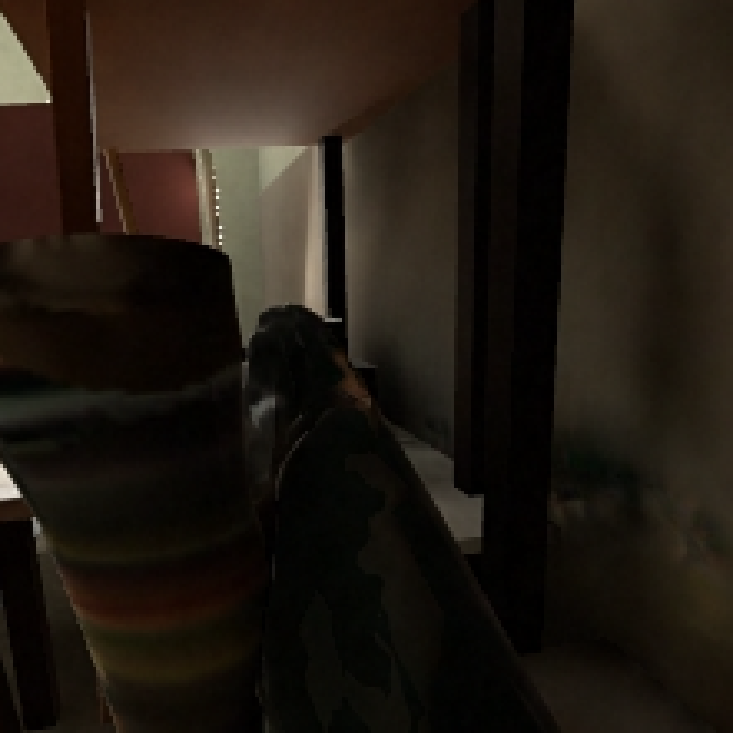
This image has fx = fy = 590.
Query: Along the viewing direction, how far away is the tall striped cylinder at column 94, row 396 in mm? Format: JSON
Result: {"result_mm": 296}
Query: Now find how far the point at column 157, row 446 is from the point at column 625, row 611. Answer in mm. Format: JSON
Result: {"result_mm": 553}
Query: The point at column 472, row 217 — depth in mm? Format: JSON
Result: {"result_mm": 779}
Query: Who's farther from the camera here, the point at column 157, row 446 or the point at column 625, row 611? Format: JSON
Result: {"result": "point at column 625, row 611"}
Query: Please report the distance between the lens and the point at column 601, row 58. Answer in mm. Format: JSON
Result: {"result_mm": 652}
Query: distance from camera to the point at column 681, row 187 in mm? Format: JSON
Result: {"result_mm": 572}
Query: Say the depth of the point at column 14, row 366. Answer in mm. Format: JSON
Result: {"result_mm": 286}
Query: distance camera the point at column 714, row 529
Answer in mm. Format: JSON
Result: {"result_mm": 557}
